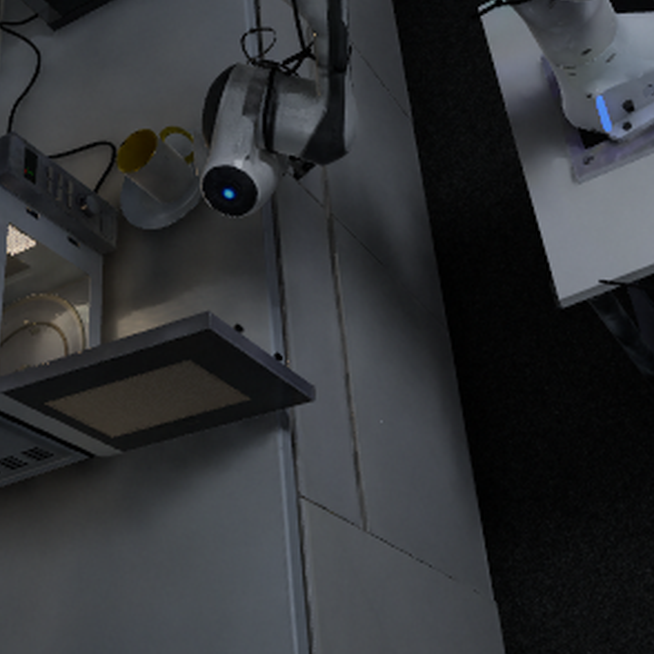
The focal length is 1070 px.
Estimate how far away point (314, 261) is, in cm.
177.9
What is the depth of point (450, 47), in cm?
285.8
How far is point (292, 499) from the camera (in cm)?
143.8
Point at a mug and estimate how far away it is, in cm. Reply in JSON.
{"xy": [139, 150], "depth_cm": 172.4}
